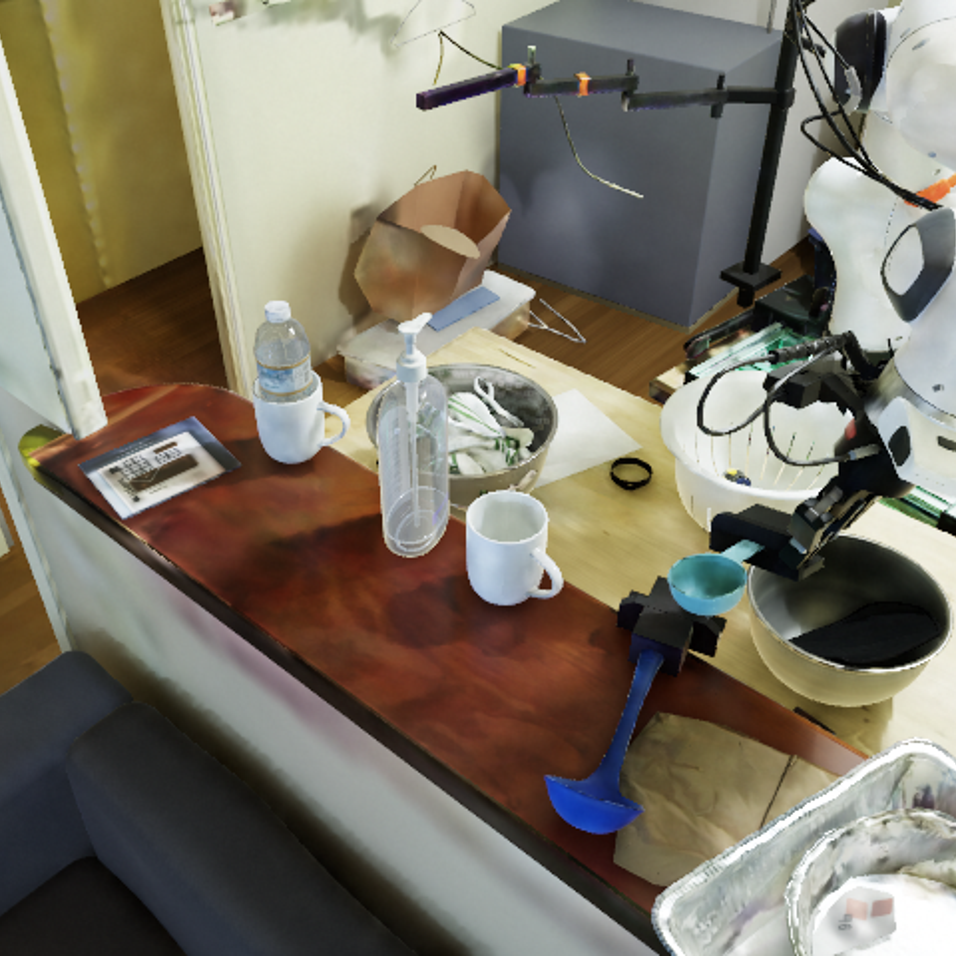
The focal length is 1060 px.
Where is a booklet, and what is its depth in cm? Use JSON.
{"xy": [146, 486], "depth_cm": 128.2}
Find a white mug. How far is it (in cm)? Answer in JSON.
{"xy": [514, 550], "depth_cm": 104.8}
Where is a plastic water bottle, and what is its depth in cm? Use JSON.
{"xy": [275, 371], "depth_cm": 122.3}
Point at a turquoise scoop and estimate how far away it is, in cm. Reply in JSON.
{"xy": [741, 534], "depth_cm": 104.5}
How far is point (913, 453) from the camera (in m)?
0.816
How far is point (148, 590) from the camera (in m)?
1.464
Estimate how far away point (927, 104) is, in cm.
96.9
